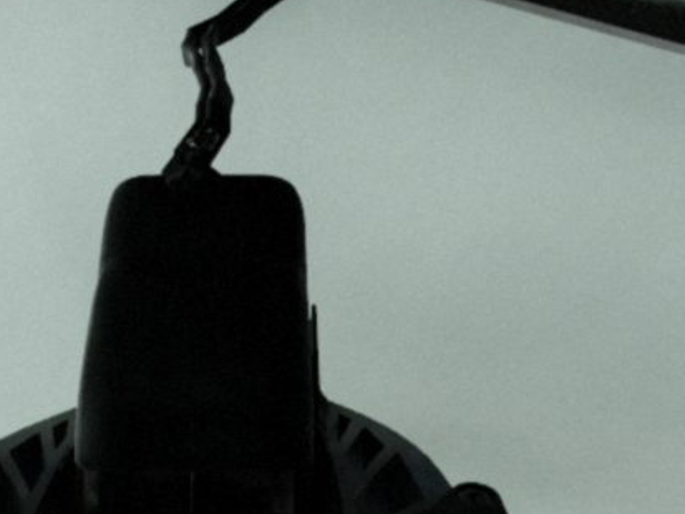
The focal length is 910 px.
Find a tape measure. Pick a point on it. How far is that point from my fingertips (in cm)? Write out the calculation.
Where the fingertips would meet: at (209, 388), depth ≈ 20.5 cm
Tape measure: at (209, 483), depth ≈ 15.2 cm
Ahead = object depth - fingertip depth = 15.2 - 20.5 = -5.3 cm
Right of the fingertips ≈ 0.3 cm
Down from the fingertips ≈ 0.1 cm
Distance = sqrt(ahead^2 + right^2 + down^2) = sqrt((-5.3)^2 + 0.3^2 + 0.1^2) = 5.3 cm
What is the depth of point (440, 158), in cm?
40.1
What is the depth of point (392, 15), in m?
0.377
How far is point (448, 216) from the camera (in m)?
0.412
